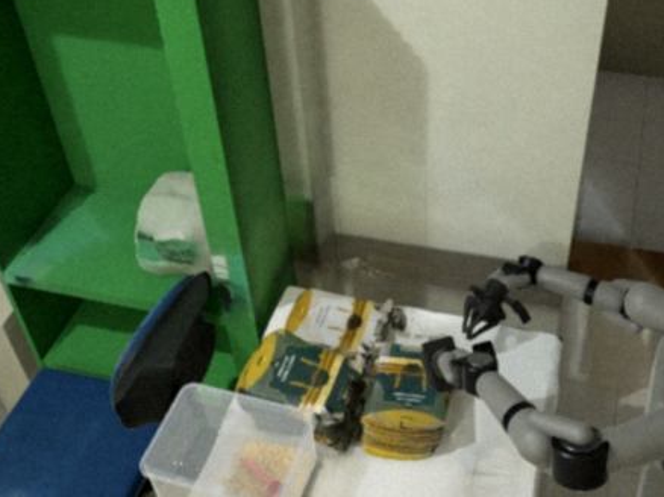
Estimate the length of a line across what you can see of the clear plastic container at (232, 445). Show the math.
Actual size ≈ 30.0 cm
Endpoints: (159, 427), (300, 462)
Size in the image = √((300 - 159)² + (462 - 427)²) = 145 px
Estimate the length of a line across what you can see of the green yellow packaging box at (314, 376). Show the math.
Actual size ≈ 22.1 cm
Endpoints: (254, 352), (348, 390)
Size in the image = √((348 - 254)² + (390 - 352)²) = 101 px
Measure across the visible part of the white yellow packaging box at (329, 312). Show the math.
Actual size ≈ 22.5 cm
Endpoints: (295, 301), (383, 331)
Size in the image = √((383 - 295)² + (331 - 301)²) = 93 px
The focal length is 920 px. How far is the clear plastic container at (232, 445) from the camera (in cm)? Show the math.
Distance = focal length × actual size / size in the image = 920 × 30.0 / 145 = 190.3 cm
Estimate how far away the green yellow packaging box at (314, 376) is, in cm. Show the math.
Distance = focal length × actual size / size in the image = 920 × 22.1 / 101 = 201.3 cm
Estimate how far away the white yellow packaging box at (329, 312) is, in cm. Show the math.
Distance = focal length × actual size / size in the image = 920 × 22.5 / 93 = 222.6 cm
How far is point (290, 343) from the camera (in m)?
2.02
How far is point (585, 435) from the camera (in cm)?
138.2
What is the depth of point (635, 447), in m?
1.40
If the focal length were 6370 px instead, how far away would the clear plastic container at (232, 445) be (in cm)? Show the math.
Distance = focal length × actual size / size in the image = 6370 × 30.0 / 145 = 1317.9 cm
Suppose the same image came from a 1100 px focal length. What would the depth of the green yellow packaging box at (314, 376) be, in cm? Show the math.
Distance = focal length × actual size / size in the image = 1100 × 22.1 / 101 = 240.7 cm
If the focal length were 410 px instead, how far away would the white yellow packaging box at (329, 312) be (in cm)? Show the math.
Distance = focal length × actual size / size in the image = 410 × 22.5 / 93 = 99.2 cm
